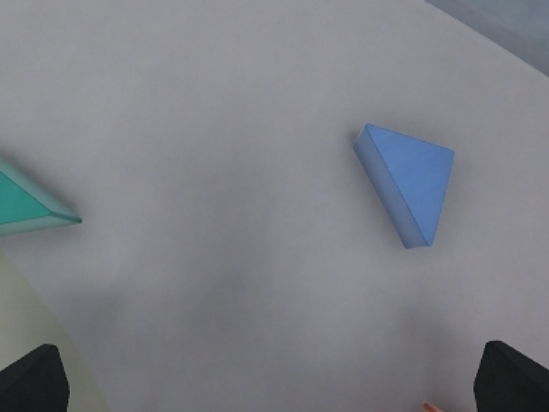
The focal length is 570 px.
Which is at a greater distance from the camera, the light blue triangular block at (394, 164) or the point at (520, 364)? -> The farther one is the light blue triangular block at (394, 164).
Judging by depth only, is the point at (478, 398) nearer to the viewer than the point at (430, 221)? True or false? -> True
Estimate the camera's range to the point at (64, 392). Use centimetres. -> Depth: 10.9 cm.
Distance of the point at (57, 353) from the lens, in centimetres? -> That's 10.6 cm.
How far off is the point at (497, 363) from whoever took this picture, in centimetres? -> 10.1 cm or so.
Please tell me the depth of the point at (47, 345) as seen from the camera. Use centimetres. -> About 10.3 cm.
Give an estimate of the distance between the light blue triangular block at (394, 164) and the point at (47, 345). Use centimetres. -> roughly 10.0 cm
